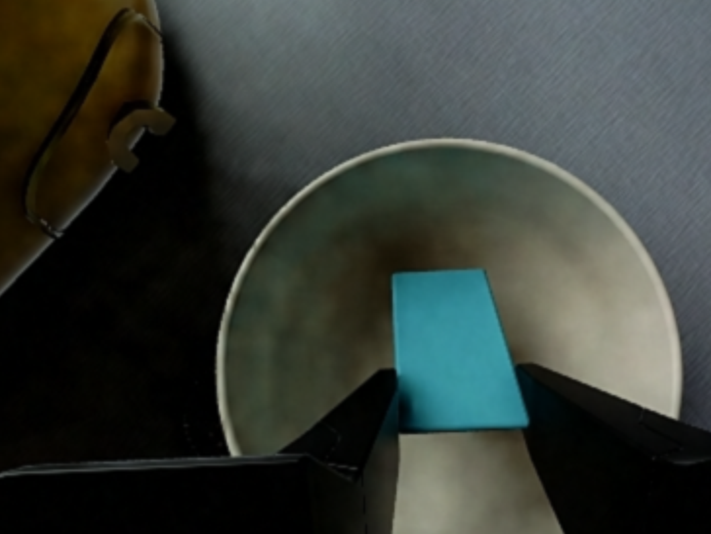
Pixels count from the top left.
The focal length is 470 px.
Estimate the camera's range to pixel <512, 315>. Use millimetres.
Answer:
The camera's distance to pixel <512, 315> comes out to 163 mm.
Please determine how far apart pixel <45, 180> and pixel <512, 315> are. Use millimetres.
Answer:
Pixel <512, 315> lies at a distance from pixel <45, 180> of about 154 mm.
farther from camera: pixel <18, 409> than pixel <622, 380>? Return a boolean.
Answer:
True
